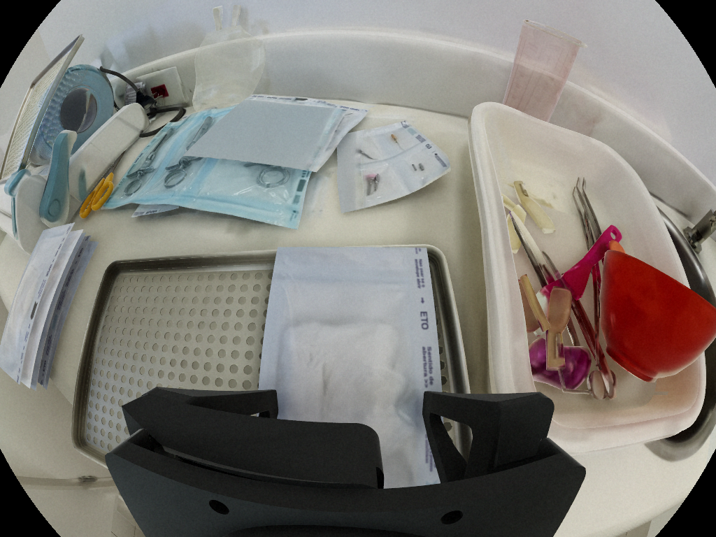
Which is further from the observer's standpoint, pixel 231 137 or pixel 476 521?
pixel 231 137

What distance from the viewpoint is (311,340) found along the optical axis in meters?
0.15

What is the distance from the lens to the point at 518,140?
235mm

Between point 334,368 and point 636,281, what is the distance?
189 mm

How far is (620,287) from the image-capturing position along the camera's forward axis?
12.1 cm

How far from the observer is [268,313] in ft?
0.54

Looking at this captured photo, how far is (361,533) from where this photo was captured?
30 mm

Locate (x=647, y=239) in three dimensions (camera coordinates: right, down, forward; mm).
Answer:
(292, -29, 167)

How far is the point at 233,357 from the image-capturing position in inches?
6.43

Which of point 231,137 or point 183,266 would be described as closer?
point 183,266

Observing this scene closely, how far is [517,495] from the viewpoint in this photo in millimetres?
31

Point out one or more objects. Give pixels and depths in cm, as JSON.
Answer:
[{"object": "small white pouch", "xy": [373, 176], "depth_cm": 24.8}, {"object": "red bowl", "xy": [657, 313], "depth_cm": 8.9}, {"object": "sterilization pouch", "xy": [287, 145], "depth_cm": 25.4}, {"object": "yellow scissors", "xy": [100, 189], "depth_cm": 25.5}, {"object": "translucent bag", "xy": [225, 57], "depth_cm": 28.4}]

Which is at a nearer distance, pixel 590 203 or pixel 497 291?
pixel 497 291

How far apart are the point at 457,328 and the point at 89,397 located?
29.6 cm

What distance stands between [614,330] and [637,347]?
0.02 meters

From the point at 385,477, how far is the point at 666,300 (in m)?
0.18

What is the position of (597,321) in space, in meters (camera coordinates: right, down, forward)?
(0.186, 0.041, 0.155)

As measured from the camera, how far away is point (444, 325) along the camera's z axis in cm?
17.3
